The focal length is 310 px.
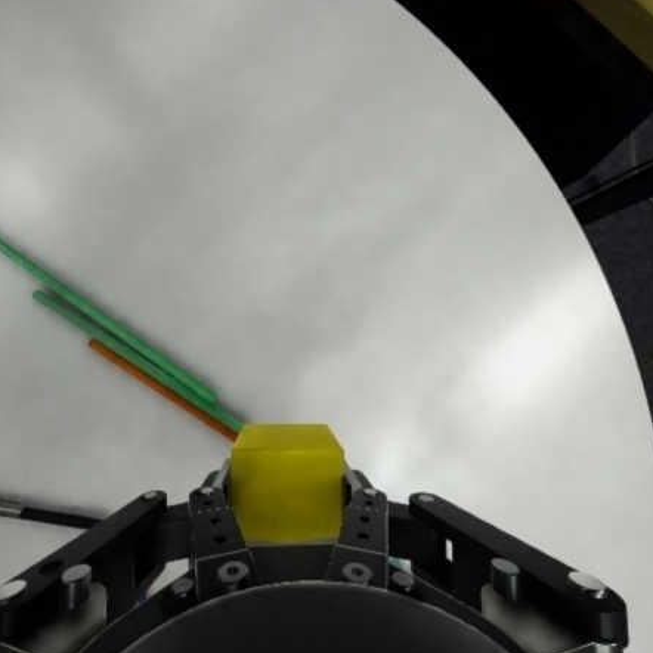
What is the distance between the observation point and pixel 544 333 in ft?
0.907

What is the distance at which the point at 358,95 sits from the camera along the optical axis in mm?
273

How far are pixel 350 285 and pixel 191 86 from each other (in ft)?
0.700

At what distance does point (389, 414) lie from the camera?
256 mm

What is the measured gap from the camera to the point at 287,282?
0.253 m

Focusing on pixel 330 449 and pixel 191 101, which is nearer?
pixel 330 449

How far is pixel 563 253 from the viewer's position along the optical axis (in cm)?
28.4

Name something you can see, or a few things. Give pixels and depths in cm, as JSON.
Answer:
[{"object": "orange stick", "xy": [185, 402], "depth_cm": 22.7}]

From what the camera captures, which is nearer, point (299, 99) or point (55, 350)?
point (55, 350)

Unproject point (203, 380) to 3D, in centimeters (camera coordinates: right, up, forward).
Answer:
(-10.3, -4.5, 23.8)

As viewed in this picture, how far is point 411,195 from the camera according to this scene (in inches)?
10.71

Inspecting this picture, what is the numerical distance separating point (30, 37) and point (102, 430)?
0.339m

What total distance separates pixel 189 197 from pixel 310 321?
0.469ft

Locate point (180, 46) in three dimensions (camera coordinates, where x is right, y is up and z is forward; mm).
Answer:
(-127, 234, 257)

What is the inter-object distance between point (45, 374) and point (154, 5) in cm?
32.3

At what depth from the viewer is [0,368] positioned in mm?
216

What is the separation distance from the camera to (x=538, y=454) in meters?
0.268

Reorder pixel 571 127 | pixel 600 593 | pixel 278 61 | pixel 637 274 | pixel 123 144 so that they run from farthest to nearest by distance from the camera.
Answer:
1. pixel 637 274
2. pixel 571 127
3. pixel 278 61
4. pixel 123 144
5. pixel 600 593
